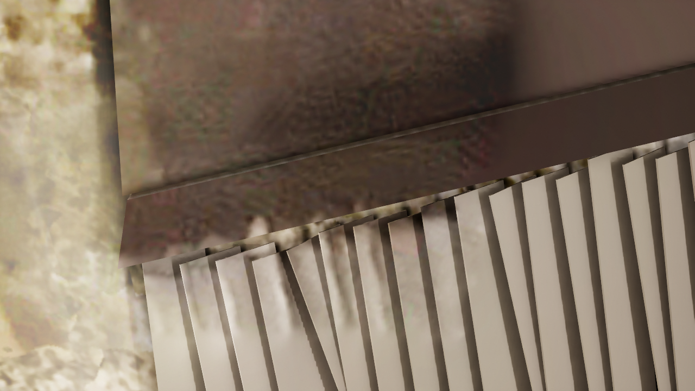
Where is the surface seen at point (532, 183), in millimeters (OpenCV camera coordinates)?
(67, -4, 302)

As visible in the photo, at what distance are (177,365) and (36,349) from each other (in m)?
0.05

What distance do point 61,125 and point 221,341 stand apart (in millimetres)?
95

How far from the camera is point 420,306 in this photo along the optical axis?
0.31 meters

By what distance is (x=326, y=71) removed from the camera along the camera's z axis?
284 millimetres

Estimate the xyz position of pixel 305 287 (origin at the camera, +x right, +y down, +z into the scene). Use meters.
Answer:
(-0.015, 0.033, 0.300)

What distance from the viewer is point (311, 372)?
31.3 cm

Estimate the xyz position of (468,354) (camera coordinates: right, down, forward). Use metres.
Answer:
(0.046, 0.060, 0.316)

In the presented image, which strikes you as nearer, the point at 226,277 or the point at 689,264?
the point at 226,277

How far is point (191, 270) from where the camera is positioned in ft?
0.97

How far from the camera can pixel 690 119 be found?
11.66 inches

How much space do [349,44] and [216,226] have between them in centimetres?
7.7

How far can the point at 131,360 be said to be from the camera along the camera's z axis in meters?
0.31

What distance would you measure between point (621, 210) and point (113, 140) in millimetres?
187

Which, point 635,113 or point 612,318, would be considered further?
point 612,318

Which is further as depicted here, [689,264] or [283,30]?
[689,264]

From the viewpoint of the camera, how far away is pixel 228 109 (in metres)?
0.28

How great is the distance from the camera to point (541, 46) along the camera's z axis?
29.0cm

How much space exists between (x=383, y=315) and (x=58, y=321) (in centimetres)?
11.9

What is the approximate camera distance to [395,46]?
0.28 meters

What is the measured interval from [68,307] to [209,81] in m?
0.10
